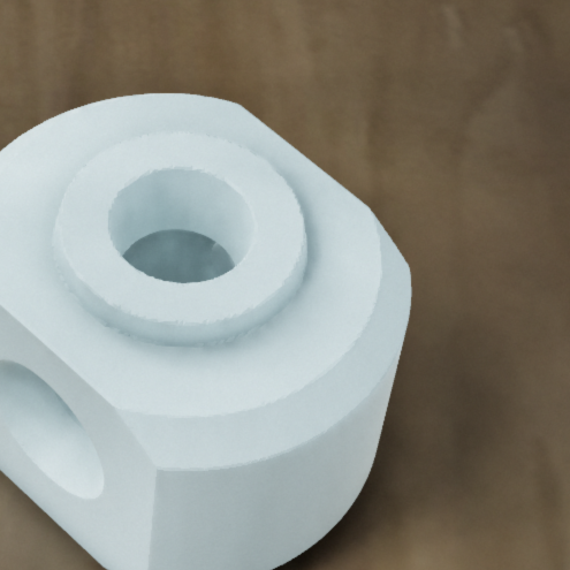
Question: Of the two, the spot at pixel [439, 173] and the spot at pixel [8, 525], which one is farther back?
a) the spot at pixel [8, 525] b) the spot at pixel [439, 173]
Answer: b

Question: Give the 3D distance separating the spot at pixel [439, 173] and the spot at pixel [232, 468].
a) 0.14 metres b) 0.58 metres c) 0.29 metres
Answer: a

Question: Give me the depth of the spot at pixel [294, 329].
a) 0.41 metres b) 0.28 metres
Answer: a

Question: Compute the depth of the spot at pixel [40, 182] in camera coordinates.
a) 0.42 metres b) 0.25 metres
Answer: a

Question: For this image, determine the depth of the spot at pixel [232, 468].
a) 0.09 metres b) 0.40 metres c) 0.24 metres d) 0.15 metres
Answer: b

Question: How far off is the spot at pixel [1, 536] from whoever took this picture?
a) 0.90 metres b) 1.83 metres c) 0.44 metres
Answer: c

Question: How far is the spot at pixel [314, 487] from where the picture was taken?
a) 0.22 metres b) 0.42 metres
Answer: b

